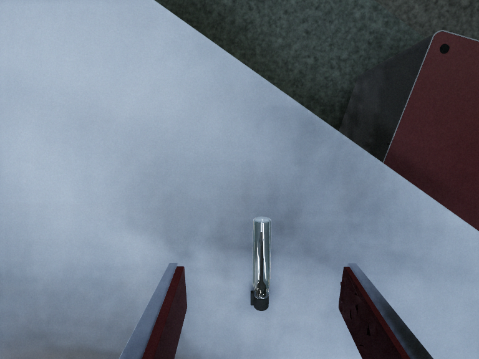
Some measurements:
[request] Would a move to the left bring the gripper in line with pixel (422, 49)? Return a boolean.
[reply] false
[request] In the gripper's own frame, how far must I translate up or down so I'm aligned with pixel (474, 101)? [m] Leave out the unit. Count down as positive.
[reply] -0.074
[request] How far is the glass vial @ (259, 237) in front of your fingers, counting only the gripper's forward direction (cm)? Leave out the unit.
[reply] 1.9
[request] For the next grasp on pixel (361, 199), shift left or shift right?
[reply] right
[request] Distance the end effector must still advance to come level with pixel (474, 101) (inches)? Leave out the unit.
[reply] 10.9
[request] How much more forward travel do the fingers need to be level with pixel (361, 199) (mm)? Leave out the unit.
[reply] 26
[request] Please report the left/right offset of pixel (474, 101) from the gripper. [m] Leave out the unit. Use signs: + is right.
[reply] +0.309
